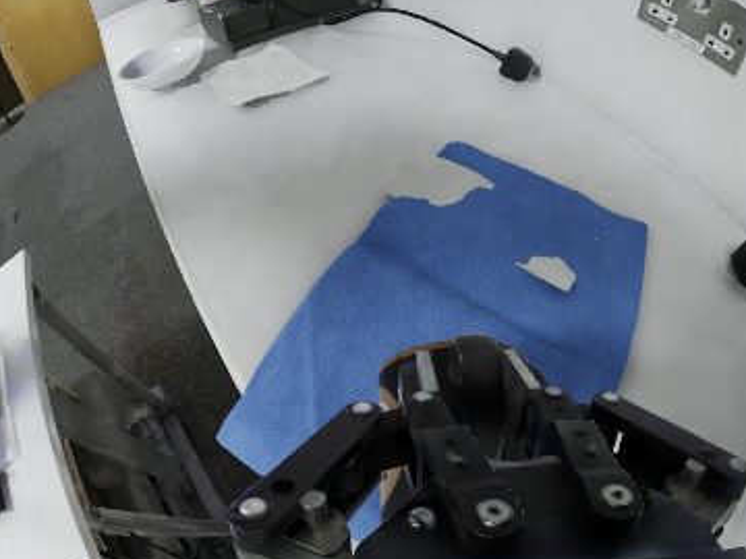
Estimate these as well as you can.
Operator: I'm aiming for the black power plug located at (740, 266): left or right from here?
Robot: right
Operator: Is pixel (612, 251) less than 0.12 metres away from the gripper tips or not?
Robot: No.
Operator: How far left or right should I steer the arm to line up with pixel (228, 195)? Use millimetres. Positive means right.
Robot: -199
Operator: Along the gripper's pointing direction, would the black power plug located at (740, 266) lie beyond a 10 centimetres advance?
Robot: Yes.
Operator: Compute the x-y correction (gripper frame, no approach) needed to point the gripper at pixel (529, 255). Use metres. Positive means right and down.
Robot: [0.092, -0.019]
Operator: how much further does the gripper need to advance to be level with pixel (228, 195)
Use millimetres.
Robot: 260
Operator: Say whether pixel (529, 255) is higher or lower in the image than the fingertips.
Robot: Higher.
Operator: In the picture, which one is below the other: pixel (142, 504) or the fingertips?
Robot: Pixel (142, 504).
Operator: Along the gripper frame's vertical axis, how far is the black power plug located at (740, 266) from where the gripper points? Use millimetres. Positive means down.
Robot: -25
